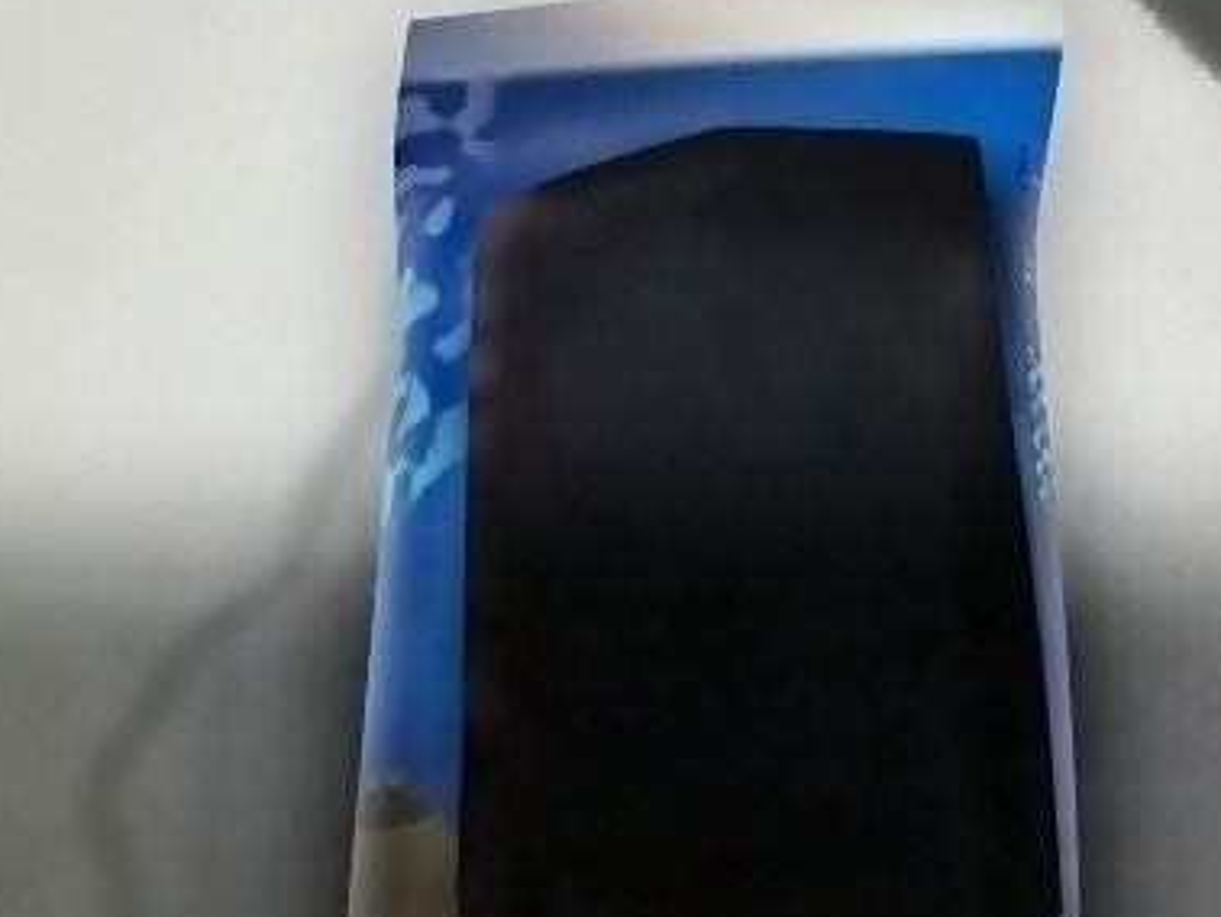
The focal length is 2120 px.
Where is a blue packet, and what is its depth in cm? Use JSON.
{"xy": [802, 608], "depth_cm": 13.4}
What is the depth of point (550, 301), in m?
0.142
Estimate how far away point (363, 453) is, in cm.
15.5
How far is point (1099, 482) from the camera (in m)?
0.154
